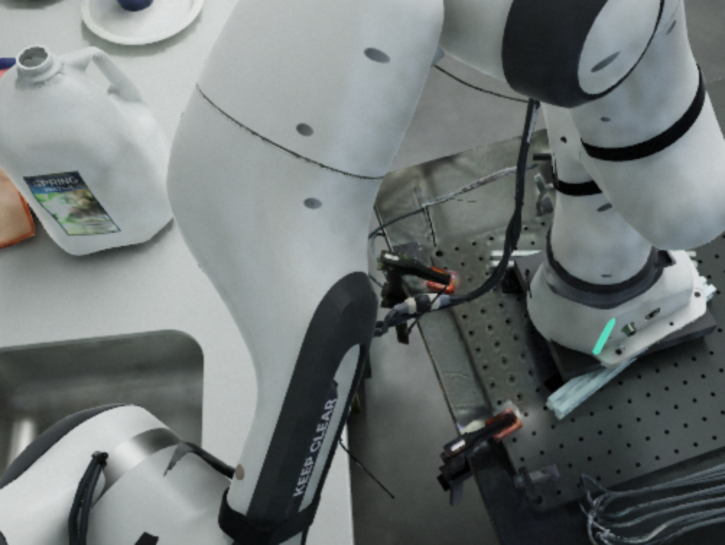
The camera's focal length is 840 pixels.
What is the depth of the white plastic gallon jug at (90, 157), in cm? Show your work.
Physical size ≈ 24.2 cm
Endpoints: (17, 55), (149, 238)
Size in the image = sqrt((149 - 17)^2 + (238 - 55)^2) = 226 px
Distance from the camera = focal length * physical size / size in the image = 840 * 24.2 / 226 = 89.9 cm
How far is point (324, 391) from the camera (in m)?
0.44
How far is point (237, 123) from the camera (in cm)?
40.5
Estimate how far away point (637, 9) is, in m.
0.43
